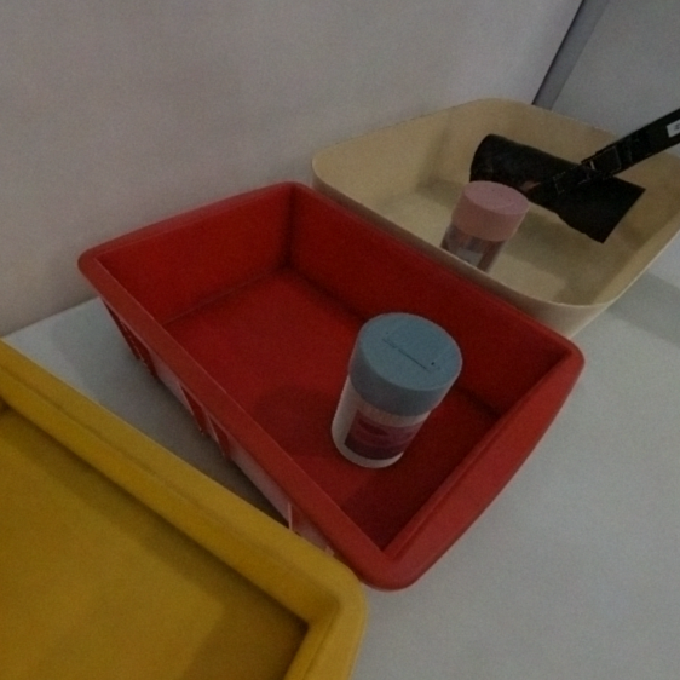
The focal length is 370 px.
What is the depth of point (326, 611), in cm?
13.8
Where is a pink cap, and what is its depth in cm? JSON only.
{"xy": [471, 212], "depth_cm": 27.4}
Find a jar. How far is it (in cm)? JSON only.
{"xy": [374, 445], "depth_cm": 20.5}
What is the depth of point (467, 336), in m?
0.244
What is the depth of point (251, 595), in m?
0.181
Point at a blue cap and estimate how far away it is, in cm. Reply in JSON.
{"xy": [381, 373], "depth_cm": 16.5}
